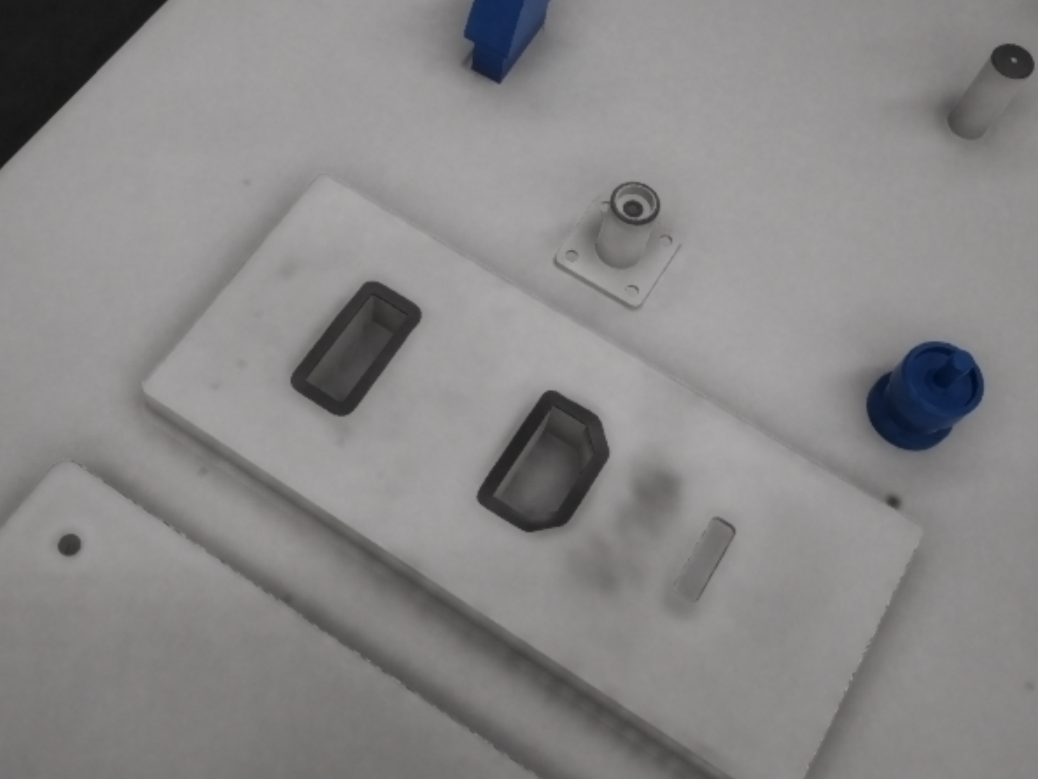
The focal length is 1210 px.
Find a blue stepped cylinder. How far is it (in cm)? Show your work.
Location: (921, 407)
Edges: (896, 365), (955, 424)
Apparent size = √((955 - 896)² + (424 - 365)²) = 83 px
Actual size ≈ 1.3 cm
Distance = focal length × actual size / apparent size = 1210 × 1.3 / 83 = 19.0 cm
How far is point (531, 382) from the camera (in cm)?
19.7
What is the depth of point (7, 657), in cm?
17.4
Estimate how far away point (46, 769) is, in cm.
16.8
